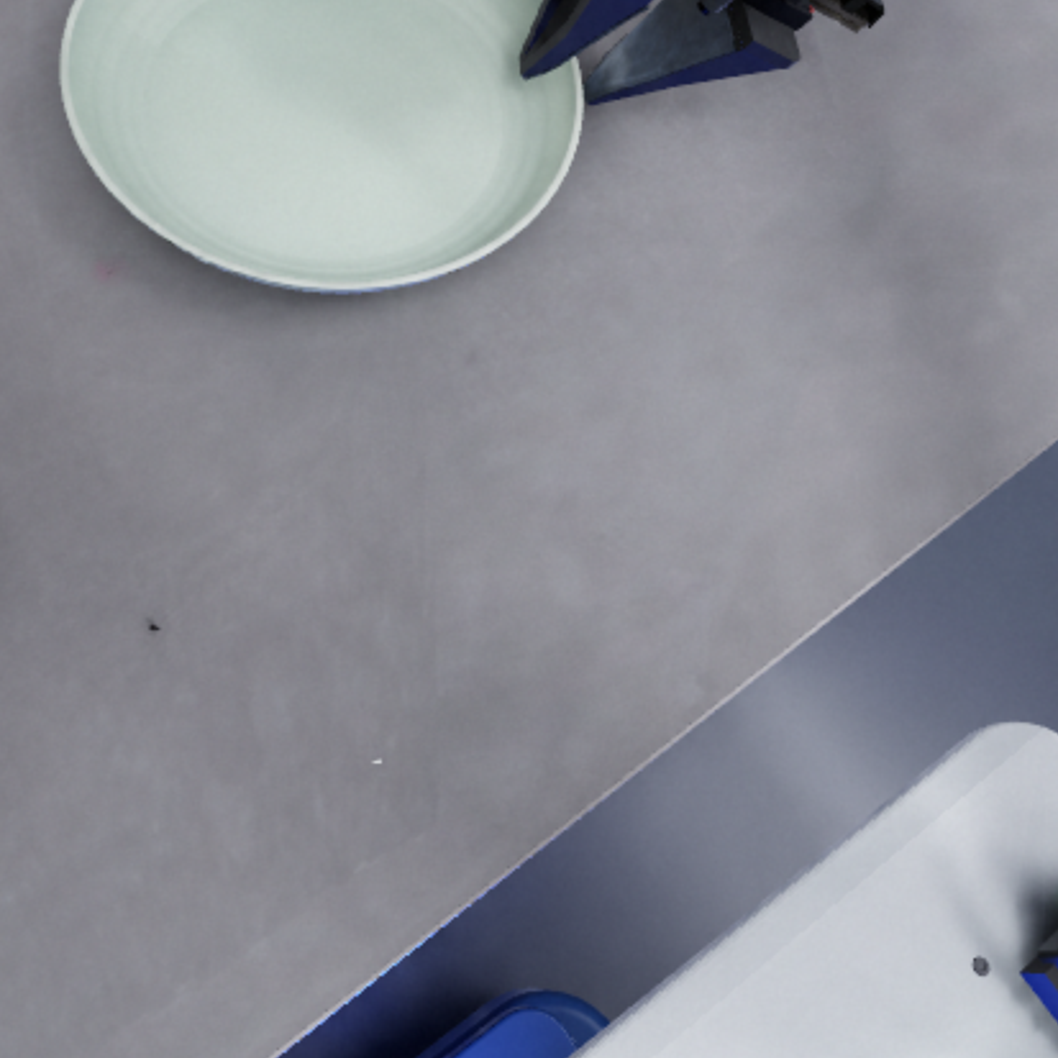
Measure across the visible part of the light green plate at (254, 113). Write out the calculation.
Actual span ≈ 19.8 cm
Opposite edges: (61, 85), (581, 85)
Span in the image = 581 − 61 = 520 px
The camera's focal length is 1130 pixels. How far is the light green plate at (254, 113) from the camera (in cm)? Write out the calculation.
Depth = focal length × actual span / span in the image = 1130 × 19.8 / 520 = 43.0 cm
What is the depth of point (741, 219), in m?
0.454
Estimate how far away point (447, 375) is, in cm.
40.7
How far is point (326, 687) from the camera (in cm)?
35.5
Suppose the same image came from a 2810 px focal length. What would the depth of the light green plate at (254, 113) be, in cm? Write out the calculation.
Depth = focal length × actual span / span in the image = 2810 × 19.8 / 520 = 107.0 cm
